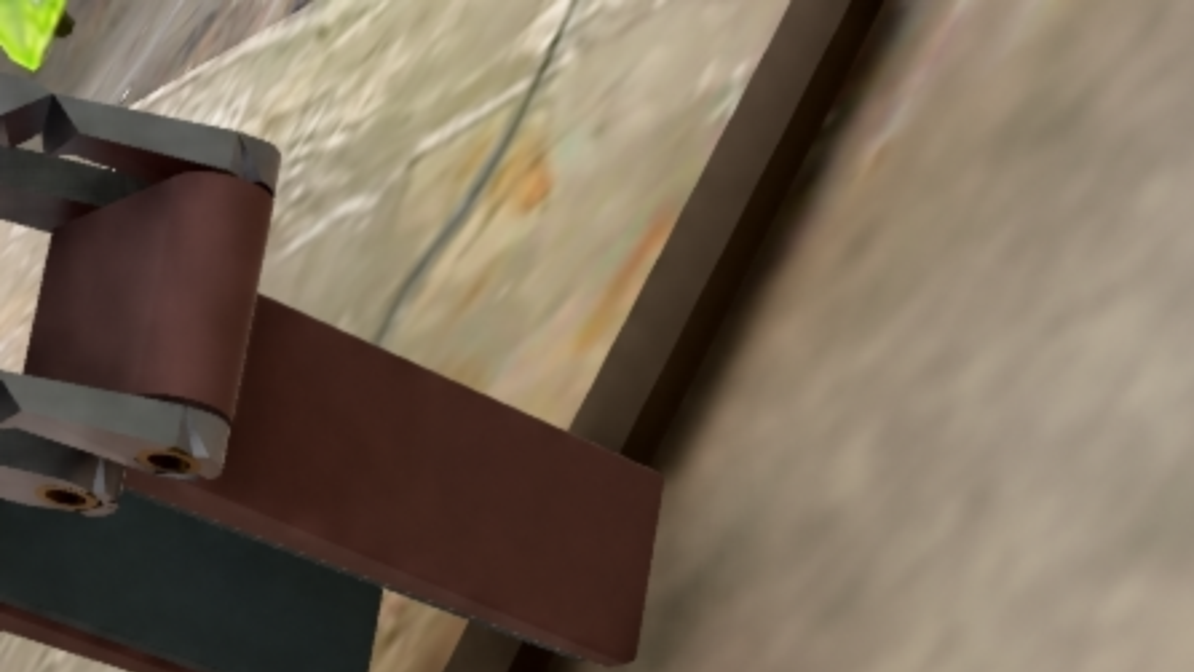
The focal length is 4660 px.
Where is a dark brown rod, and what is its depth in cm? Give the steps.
Pixel: (769, 161)
Endpoints: (688, 196), (765, 236)
Size in pixels = √((765 − 688)² + (236 − 196)²) = 87 px
Physical size ≈ 1.0 cm
Depth = focal length × physical size ÷ size in pixels = 4660 × 1.0 ÷ 87 = 53.6 cm
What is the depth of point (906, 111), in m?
0.53
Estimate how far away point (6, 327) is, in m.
0.80
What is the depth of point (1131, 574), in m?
0.41
